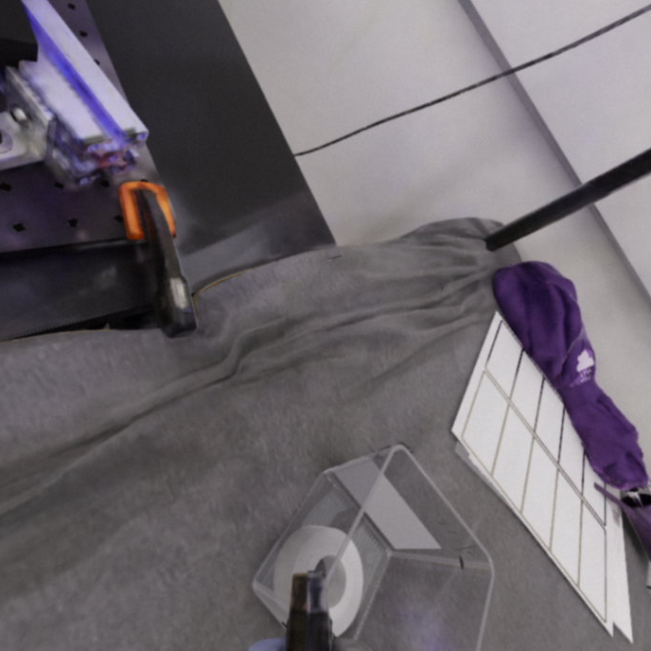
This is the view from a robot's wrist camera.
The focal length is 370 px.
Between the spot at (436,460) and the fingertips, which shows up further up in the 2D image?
the spot at (436,460)
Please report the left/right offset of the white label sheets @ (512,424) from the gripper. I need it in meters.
0.226 m right
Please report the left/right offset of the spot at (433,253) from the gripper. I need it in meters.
0.154 m right
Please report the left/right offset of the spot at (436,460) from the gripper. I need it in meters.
0.114 m right
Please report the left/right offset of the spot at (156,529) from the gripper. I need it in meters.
0.080 m left
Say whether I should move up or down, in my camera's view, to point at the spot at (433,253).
up
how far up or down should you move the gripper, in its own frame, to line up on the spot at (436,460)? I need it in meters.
0.015 m down
